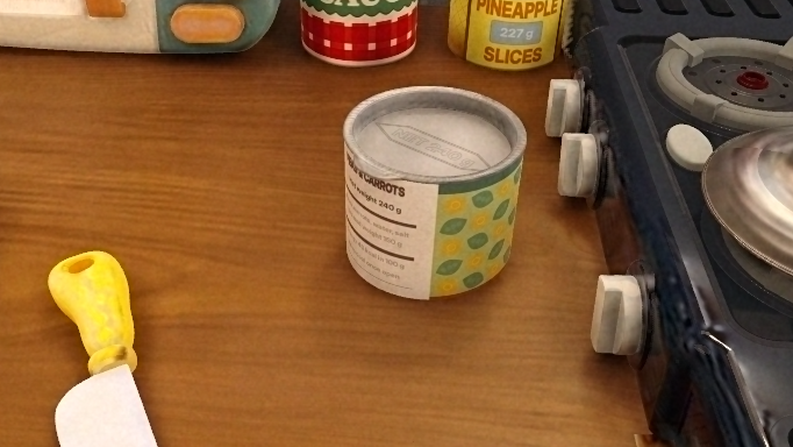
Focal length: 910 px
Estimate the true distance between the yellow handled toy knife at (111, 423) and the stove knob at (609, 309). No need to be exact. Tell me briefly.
Estimated: 0.17 meters.
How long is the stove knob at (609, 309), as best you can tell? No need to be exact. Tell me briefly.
Approximately 0.03 meters.
